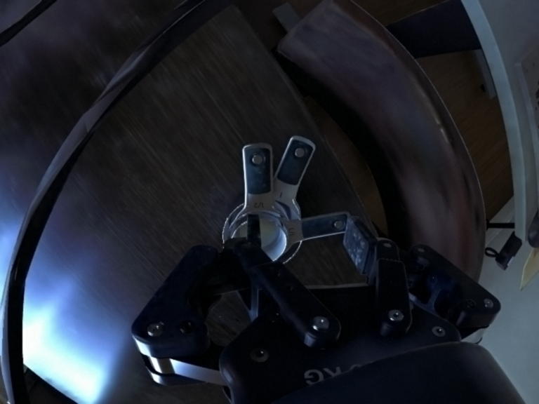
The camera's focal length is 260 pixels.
(1) The gripper should point straight at point 193,78. How far must it move in each in-plane direction? [inches]
Solution: 3.8 inches left / 4.4 inches up
(2) How far laterally do the gripper fingers have to travel to be aligned with point 158,223? [inches]
Solution: 6.0 inches left
(3) left or right of the jaws: point 20,217
Solution: Left
(4) How much more forward travel do the fingers need to be level with the silver container at 283,185? [inches]
Solution: 3.7 inches
